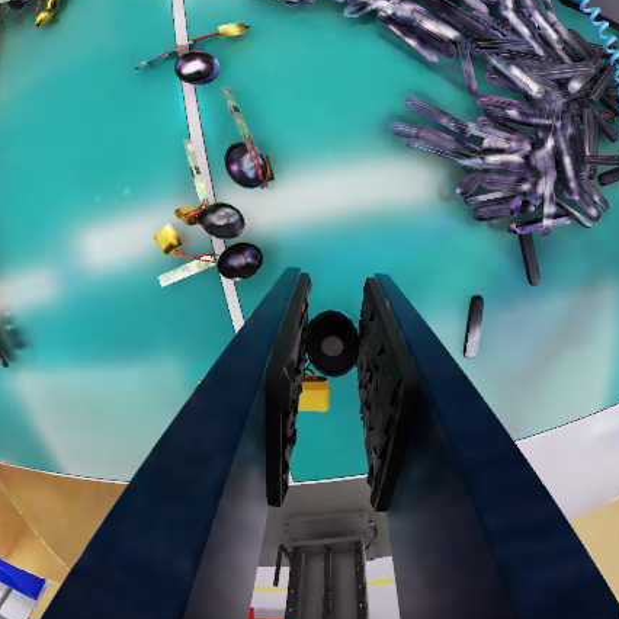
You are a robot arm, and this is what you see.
The estimated depth of the spot at pixel (531, 459) from the camera is 103.5 centimetres.
The distance of the spot at pixel (337, 257) from the spot at pixel (15, 48) is about 20.5 centimetres.
A string stretched from the spot at pixel (313, 223) to the spot at pixel (6, 439) would measure 26.6 centimetres.
Going straight from the spot at pixel (98, 18) to the spot at pixel (531, 459) covers 144.9 centimetres.
Looking through the camera, the spot at pixel (15, 48) is about 10.7 centimetres away.
Of the spot at pixel (337, 257) and the spot at pixel (6, 439), the shallower in depth is the spot at pixel (337, 257).
